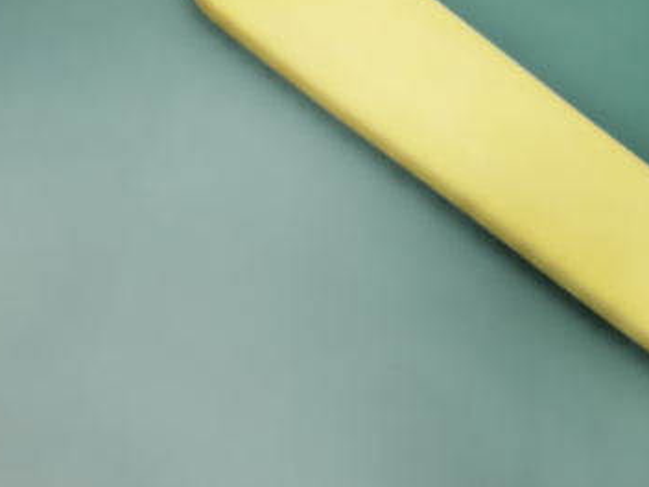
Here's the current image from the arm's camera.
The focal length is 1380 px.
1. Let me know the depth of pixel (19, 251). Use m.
0.212
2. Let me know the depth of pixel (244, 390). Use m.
0.204
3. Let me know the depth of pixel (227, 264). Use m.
0.212
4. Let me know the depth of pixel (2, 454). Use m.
0.199
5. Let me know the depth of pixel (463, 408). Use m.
0.204
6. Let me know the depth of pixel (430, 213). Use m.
0.217
